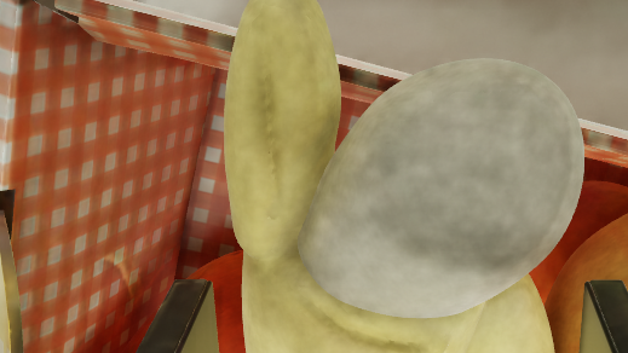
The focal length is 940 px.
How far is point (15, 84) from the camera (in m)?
0.21
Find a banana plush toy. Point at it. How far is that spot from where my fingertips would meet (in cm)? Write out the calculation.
Where the fingertips would meet: pixel (399, 307), depth ≈ 19.2 cm
Banana plush toy: pixel (432, 175), depth ≈ 16.7 cm
Ahead = object depth - fingertip depth = 16.7 - 19.2 = -2.5 cm
Right of the fingertips ≈ 0.6 cm
Down from the fingertips ≈ -2.4 cm
Total distance = √(ahead² + right² + down²) = √((-2.5)² + 0.6² + (-2.4)²) = 3.5 cm
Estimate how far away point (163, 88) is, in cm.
26.9
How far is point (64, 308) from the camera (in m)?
0.26
